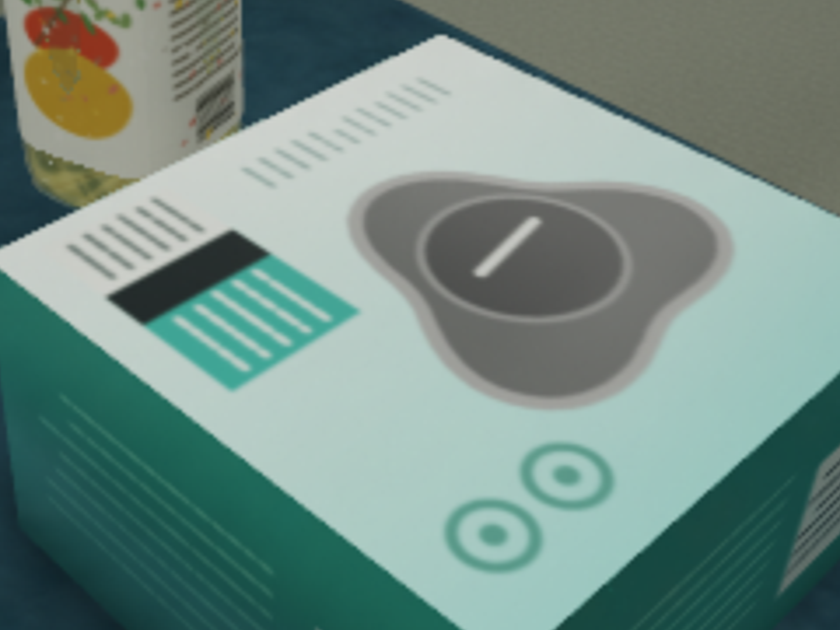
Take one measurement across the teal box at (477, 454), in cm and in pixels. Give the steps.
Physical span ~ 21.3 cm
Opposite edges: (13, 241), (797, 602)
Span in pixels = sqrt((797 - 13)**2 + (602 - 241)**2) = 863 px
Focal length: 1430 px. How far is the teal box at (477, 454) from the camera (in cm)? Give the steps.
Depth = focal length * physical span / span in pixels = 1430 * 21.3 / 863 = 35.3 cm
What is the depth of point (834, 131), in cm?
193.0
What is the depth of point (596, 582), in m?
0.262
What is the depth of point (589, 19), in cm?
219.6
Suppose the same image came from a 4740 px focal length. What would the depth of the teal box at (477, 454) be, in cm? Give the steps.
Depth = focal length * physical span / span in pixels = 4740 * 21.3 / 863 = 117.0 cm
